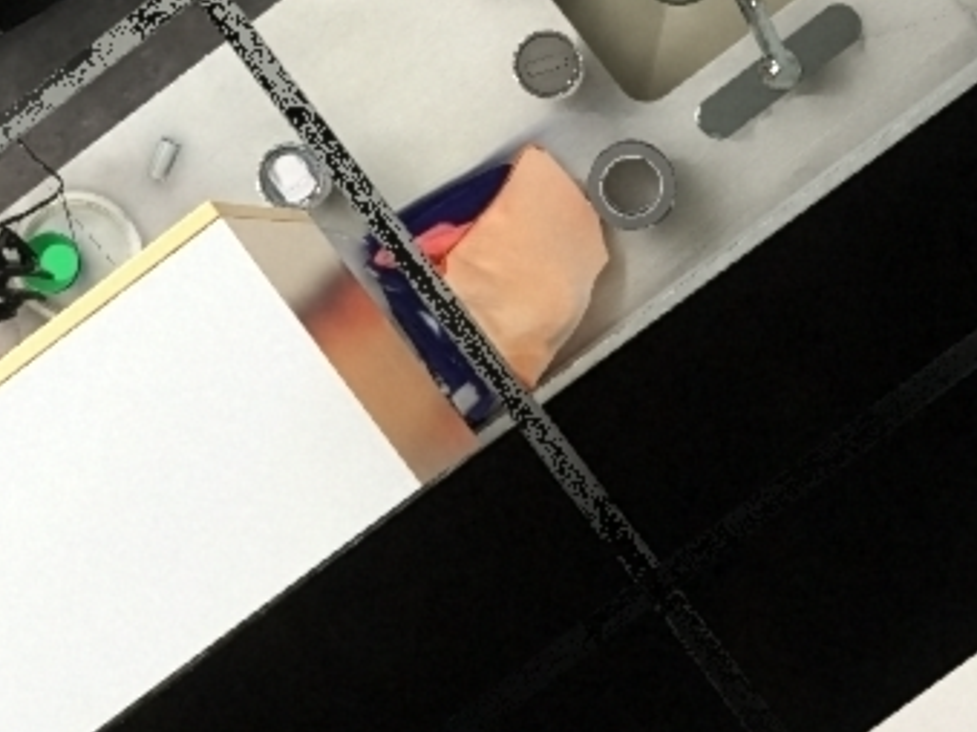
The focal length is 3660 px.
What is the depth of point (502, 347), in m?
4.72
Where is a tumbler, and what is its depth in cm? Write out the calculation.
Location: (551, 59)
Edges: (523, 40), (573, 90)
Size in pixels = √((573 - 523)² + (90 - 40)²) = 71 px
Actual size ≈ 9.0 cm
Depth = focal length · actual size / size in pixels = 3660 · 9.0 / 71 = 463.9 cm
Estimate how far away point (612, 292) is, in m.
4.77
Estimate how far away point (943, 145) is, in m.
5.56
